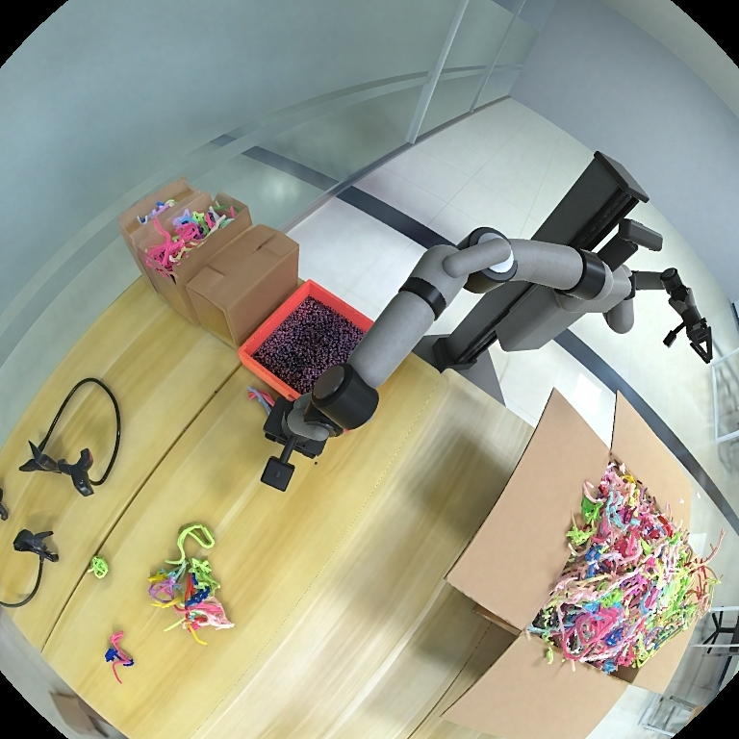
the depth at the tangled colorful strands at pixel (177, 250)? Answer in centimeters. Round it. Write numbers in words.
Fifty-one centimetres

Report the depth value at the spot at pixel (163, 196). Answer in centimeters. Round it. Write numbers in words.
Fifty-nine centimetres

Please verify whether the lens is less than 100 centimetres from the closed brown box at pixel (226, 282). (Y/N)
Y

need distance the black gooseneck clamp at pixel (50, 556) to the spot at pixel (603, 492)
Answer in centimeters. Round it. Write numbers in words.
One hundred fourteen centimetres

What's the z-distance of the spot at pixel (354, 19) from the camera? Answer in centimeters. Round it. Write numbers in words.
Eighty-six centimetres

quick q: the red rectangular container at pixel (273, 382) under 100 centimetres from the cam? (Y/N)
Y

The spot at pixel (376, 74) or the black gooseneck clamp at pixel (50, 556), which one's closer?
The black gooseneck clamp at pixel (50, 556)

